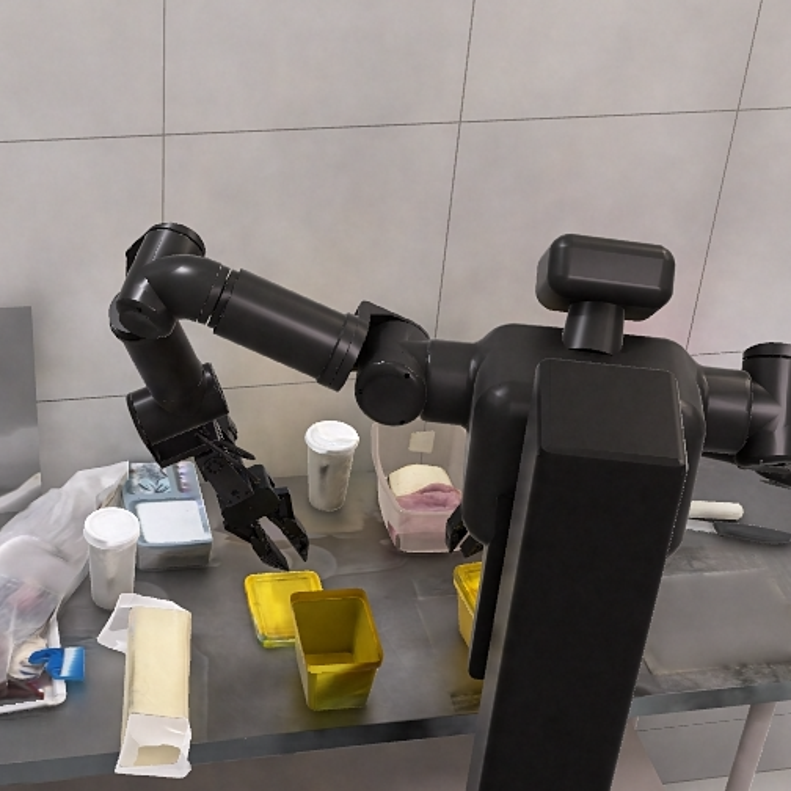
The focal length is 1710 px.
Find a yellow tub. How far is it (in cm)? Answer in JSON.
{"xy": [335, 650], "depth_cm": 251.4}
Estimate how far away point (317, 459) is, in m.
2.72
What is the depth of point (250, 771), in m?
3.14
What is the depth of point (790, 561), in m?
2.74
